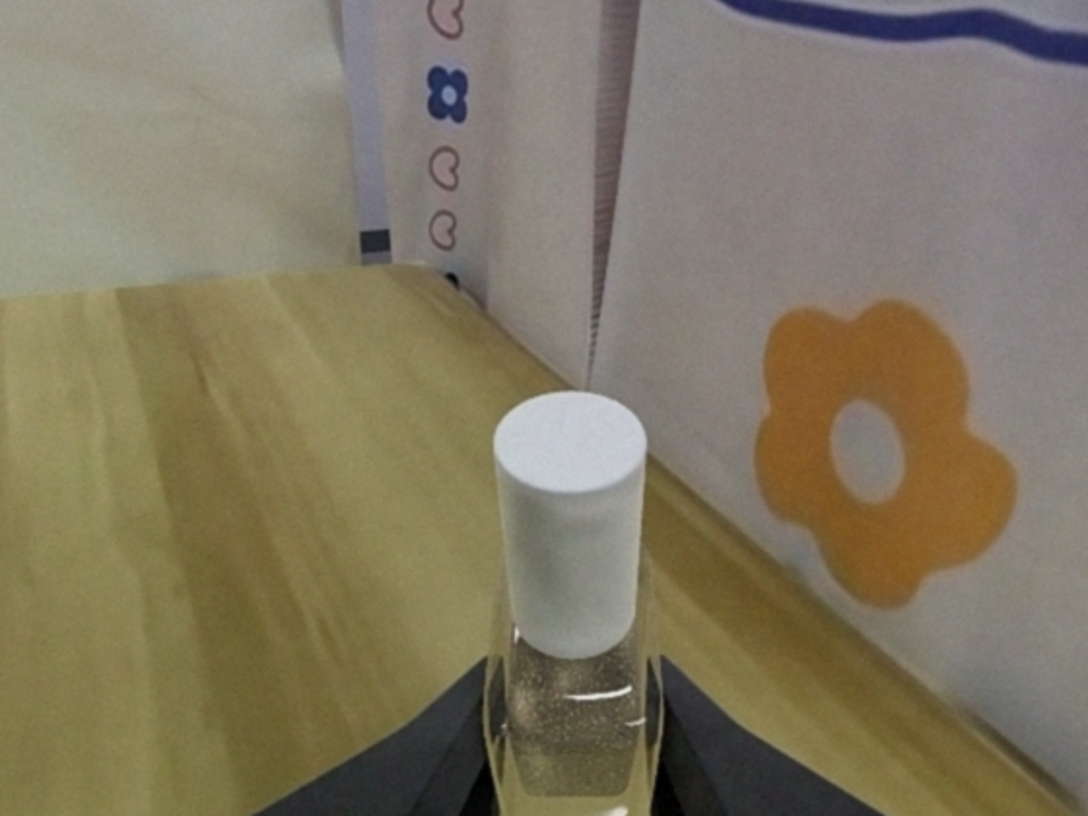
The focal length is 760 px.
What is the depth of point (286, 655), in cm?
24.9
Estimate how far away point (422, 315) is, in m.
0.49
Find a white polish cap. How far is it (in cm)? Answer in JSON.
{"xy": [579, 543], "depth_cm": 7.8}
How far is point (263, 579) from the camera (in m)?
0.28
